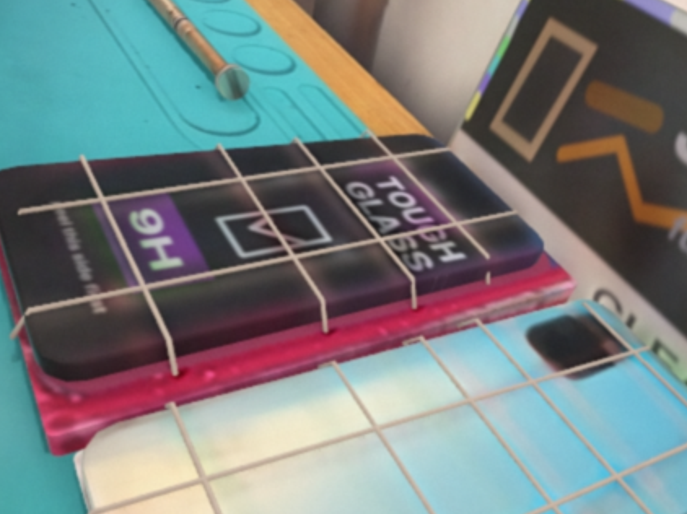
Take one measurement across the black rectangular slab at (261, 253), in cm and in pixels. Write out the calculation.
Real size ≈ 16.6 cm
Edge pixels: (10, 275), (533, 230)
Size in the image = √((533 − 10)² + (275 − 230)²) = 525 px
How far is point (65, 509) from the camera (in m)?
0.14
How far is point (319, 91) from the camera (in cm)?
29.8
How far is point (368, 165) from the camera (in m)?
0.23
